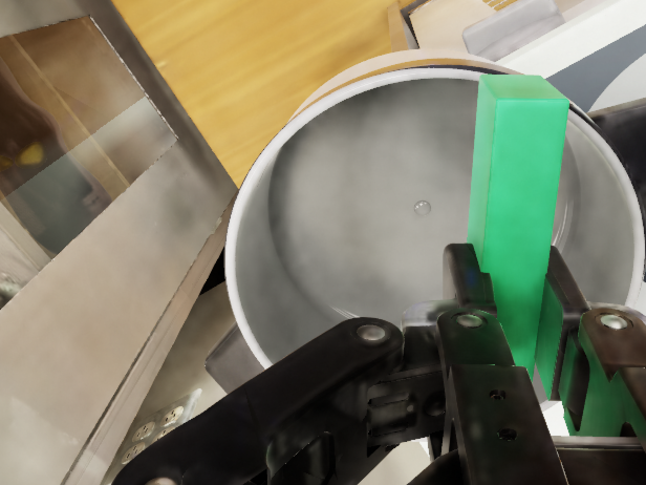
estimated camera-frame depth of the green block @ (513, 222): 14 cm.
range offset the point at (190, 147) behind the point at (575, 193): 75 cm.
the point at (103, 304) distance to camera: 64 cm.
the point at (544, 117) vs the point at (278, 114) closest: The point at (544, 117).
